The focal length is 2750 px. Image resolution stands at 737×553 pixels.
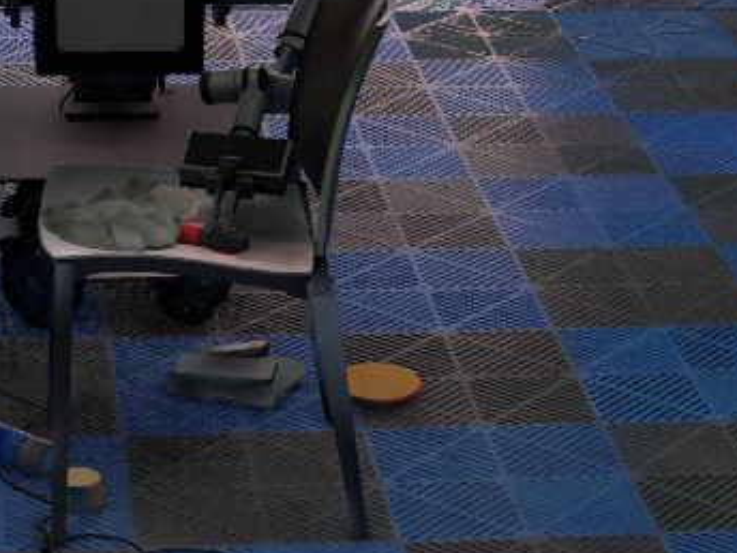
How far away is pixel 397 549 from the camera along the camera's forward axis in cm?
413.7

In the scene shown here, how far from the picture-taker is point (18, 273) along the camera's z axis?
483.2 centimetres

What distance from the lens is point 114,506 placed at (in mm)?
4222

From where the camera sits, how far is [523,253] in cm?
528.3

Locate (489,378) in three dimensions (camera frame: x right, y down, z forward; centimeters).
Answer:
(20.8, 17.5, 473.1)

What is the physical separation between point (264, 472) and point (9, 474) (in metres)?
0.403

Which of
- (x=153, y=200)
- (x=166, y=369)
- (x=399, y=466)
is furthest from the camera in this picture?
(x=166, y=369)

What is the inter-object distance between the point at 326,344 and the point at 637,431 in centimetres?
74.8

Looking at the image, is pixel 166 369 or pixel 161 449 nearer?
pixel 161 449

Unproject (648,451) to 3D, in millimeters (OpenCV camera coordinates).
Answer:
(454, 284, 4483)

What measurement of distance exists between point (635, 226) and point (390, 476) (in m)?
1.261

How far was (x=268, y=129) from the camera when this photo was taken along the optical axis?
232.39 inches

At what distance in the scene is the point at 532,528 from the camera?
4216 millimetres

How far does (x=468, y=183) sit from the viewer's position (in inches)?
222.33

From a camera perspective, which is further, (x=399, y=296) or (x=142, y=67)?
(x=399, y=296)

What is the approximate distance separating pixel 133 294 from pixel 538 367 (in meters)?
0.771

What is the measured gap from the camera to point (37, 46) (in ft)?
15.188

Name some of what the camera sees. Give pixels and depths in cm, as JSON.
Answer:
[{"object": "dark chair", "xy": [318, 112], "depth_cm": 423.2}, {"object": "grey cloth", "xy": [138, 202], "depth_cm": 408.6}]
